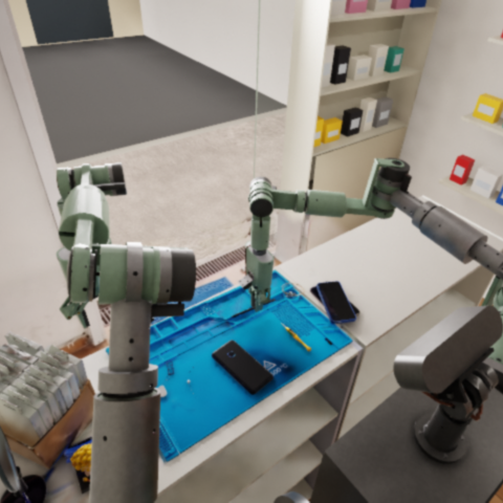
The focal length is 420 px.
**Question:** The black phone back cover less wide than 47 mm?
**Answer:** No

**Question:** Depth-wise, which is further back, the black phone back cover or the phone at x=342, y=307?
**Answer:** phone

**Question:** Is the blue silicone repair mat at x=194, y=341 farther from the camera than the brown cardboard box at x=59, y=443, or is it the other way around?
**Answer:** blue silicone repair mat

